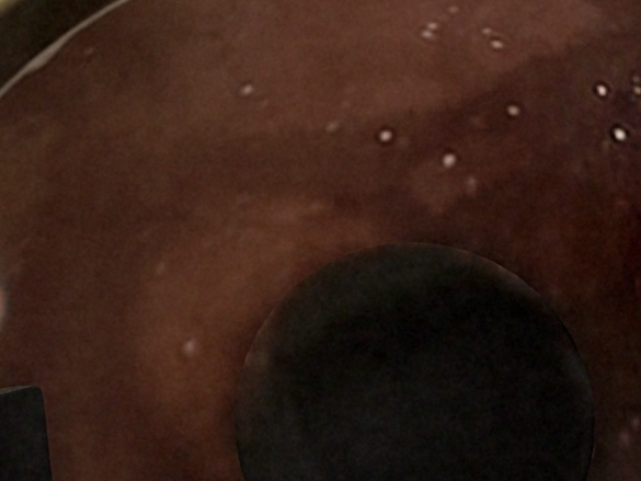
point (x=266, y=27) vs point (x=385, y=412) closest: point (x=385, y=412)
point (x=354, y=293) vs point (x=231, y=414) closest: point (x=354, y=293)
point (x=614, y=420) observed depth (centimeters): 15.4
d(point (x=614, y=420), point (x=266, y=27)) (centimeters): 9.1
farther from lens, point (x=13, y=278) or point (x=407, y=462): point (x=13, y=278)
